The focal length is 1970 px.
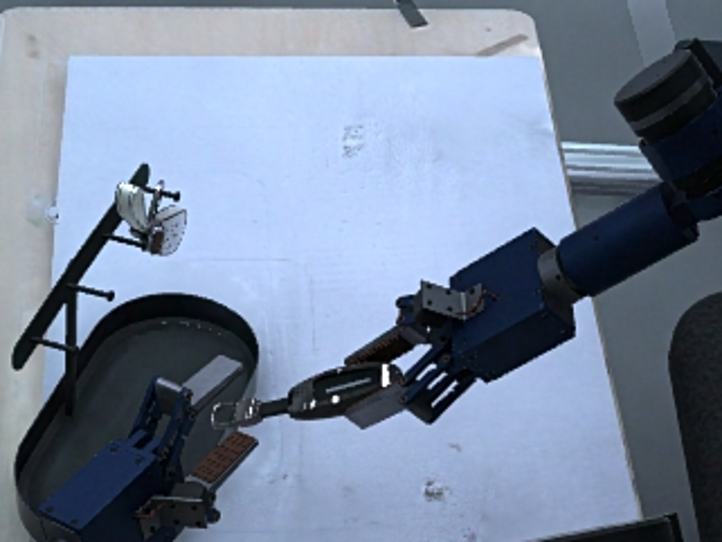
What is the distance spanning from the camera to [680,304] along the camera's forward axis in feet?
9.131

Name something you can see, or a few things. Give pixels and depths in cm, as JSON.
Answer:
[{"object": "white key fob", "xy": [160, 230], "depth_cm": 163.4}, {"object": "dark key fob", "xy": [309, 405], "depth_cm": 149.6}]

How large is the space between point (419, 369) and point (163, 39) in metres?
0.820

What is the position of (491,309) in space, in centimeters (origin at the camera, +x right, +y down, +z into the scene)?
(9.4, 2.8, 142.0)

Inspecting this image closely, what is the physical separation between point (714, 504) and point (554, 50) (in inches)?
55.80

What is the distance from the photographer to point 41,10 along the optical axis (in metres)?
2.182

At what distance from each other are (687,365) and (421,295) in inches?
28.53

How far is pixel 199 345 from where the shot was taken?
69.58 inches

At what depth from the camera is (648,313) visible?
2.766 metres

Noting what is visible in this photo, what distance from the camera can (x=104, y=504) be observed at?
52.13 inches

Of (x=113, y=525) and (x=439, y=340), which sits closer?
(x=113, y=525)

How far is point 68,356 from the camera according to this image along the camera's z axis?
164.6cm

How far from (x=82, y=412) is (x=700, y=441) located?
662mm

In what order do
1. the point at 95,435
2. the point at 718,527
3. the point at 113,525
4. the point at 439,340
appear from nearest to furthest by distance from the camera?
the point at 113,525 < the point at 439,340 < the point at 95,435 < the point at 718,527

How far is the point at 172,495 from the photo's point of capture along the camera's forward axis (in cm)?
136.4

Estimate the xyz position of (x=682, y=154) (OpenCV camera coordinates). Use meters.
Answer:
(0.215, -0.078, 1.316)

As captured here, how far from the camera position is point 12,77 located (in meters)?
2.088

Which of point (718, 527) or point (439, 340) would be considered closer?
point (439, 340)
